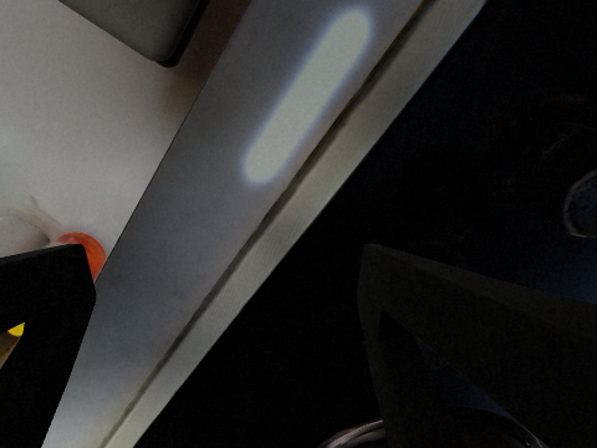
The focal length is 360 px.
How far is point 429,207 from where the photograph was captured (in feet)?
0.66

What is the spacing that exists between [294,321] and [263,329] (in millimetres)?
20

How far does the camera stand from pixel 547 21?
167mm

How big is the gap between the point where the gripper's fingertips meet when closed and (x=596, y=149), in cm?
15.3

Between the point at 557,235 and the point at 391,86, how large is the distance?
0.13m

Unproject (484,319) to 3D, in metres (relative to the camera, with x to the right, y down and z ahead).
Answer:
(0.018, 0.009, 0.038)

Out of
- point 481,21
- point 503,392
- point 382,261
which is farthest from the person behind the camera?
point 481,21

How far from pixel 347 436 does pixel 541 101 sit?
24.3 cm

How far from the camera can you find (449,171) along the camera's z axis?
0.19 m

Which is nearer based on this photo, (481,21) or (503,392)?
(503,392)

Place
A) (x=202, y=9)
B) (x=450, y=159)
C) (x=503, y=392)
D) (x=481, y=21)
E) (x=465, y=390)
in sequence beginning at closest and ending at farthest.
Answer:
(x=503, y=392) < (x=481, y=21) < (x=450, y=159) < (x=465, y=390) < (x=202, y=9)

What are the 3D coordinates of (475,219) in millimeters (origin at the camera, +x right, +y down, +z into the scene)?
(94, -2, 207)

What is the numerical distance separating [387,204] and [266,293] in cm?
8.4

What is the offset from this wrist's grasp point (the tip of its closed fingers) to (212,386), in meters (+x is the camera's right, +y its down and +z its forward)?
(-0.043, 0.100, 0.166)

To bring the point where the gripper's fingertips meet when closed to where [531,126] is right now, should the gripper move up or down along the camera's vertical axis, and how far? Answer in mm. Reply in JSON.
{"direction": "up", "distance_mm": 56}

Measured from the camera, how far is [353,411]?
267 mm

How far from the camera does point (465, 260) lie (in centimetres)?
21.8

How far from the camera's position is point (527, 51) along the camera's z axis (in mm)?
172

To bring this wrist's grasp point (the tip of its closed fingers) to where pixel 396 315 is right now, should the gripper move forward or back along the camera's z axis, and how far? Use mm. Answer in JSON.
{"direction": "back", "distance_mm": 18}

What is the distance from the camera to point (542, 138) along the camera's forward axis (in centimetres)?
17.2

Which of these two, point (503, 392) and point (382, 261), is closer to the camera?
point (503, 392)

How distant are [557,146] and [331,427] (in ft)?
0.75

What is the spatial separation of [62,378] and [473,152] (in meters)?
0.19

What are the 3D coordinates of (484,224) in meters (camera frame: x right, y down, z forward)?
(0.100, 0.000, 0.209)

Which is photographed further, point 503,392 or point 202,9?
point 202,9

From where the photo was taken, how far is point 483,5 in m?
0.16

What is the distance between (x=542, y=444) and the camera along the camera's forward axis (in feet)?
1.00
